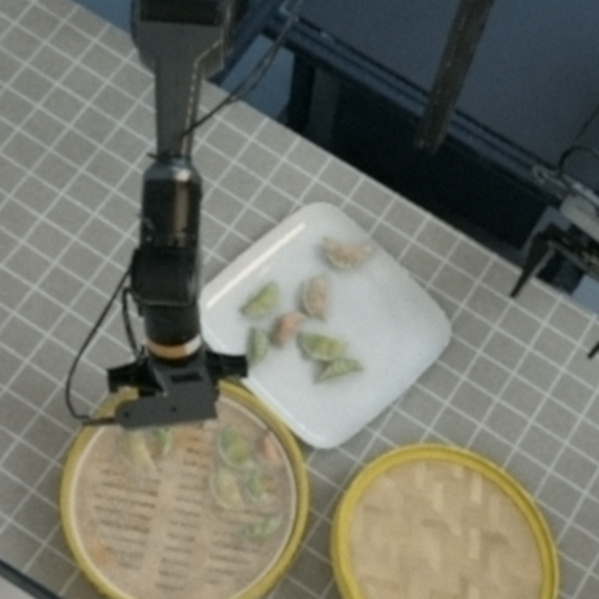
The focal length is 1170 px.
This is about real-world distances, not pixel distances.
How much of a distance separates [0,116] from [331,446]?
594mm

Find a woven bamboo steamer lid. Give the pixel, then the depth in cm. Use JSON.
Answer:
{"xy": [460, 554], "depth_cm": 129.2}

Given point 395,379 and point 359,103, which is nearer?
point 395,379

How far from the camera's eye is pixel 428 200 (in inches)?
81.01

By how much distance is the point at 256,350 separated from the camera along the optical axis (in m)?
1.38

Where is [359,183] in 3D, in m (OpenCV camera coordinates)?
(0.077, -0.148, 1.499)

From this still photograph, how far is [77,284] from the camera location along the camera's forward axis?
142.4 centimetres

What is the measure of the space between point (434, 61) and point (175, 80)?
1.882 feet

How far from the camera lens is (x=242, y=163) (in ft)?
4.92

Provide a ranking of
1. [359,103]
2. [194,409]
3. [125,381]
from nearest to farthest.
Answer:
[194,409]
[125,381]
[359,103]

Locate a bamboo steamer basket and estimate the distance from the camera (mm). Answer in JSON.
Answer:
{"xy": [74, 457], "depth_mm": 1277}

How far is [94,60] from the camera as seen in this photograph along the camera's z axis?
153.7 cm

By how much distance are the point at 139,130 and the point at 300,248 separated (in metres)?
0.26

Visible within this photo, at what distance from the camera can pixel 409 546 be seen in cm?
127.8

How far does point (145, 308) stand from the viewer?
43.75 inches

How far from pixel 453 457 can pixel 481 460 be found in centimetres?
3.3

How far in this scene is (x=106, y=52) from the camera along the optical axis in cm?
154.2

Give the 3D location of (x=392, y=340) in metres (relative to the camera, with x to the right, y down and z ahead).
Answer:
(0.113, 0.050, 1.417)

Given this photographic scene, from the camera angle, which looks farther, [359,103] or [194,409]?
[359,103]
